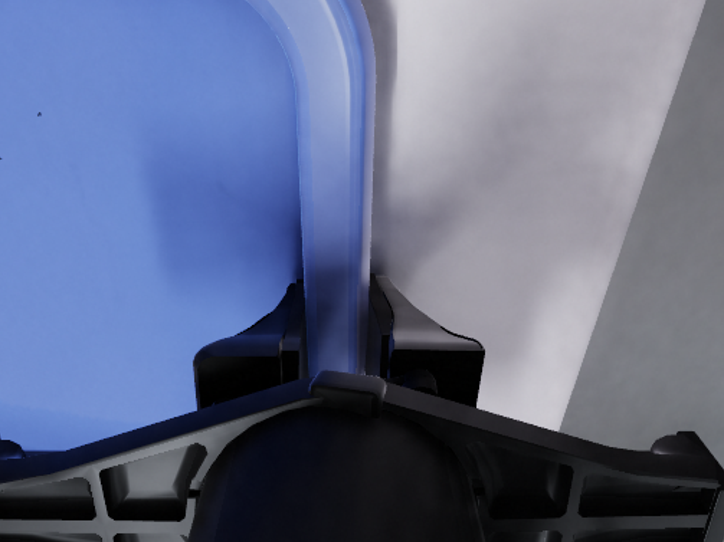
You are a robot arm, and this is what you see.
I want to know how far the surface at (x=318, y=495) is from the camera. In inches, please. 3.9 in
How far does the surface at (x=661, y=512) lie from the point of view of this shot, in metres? 0.131 m
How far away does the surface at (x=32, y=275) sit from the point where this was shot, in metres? 0.227 m
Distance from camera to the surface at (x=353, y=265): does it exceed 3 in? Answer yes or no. yes
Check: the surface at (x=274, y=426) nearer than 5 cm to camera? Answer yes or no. no
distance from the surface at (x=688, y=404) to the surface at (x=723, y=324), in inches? 8.2 in
